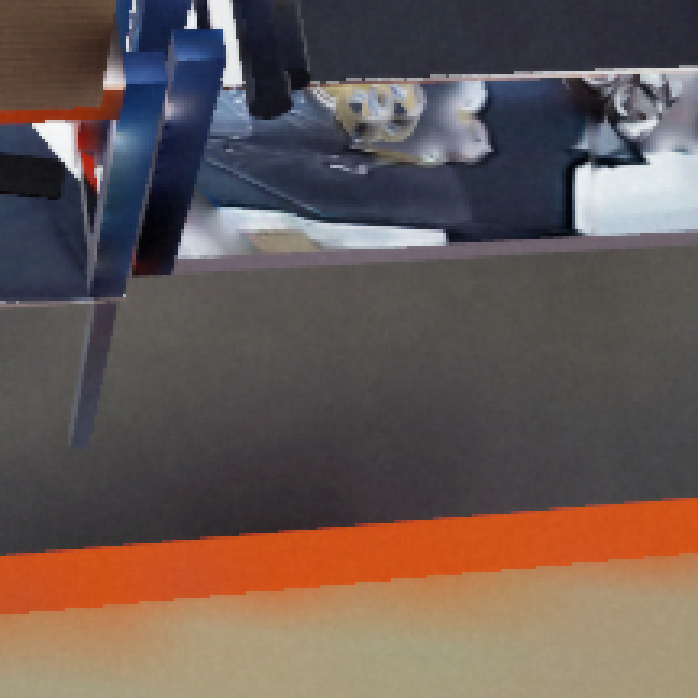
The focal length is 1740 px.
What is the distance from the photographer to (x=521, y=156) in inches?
128.95

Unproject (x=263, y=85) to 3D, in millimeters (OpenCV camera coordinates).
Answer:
(-119, -362, 2416)

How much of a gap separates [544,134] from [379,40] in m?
0.80

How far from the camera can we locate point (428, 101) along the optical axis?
328.3 centimetres

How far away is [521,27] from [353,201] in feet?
2.04

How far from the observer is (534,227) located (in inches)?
126.83

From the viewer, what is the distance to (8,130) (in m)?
3.08

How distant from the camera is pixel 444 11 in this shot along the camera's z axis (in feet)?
8.58

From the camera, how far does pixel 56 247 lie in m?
3.00

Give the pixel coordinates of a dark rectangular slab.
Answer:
[460, 4]

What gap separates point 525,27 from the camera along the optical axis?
8.639 ft

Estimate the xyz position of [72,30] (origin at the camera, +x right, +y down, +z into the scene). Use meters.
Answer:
(-0.346, -0.398, 2.179)

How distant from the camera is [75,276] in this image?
299.0 centimetres
